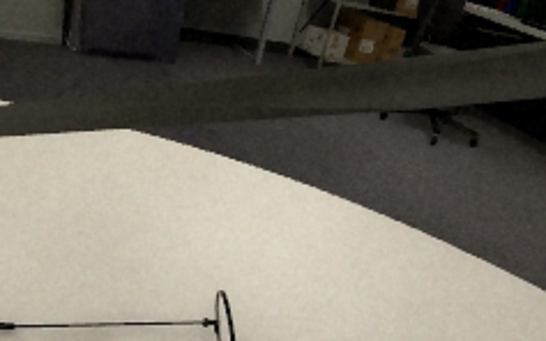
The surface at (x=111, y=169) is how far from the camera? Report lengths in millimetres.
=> 354 millimetres
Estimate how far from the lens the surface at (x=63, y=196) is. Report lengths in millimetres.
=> 308 millimetres
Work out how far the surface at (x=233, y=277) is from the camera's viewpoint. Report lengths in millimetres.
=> 284 millimetres
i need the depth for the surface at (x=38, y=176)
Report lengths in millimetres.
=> 321 millimetres
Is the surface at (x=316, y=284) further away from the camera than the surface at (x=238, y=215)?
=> No
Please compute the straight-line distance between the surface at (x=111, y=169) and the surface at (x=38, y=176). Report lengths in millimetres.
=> 49 millimetres
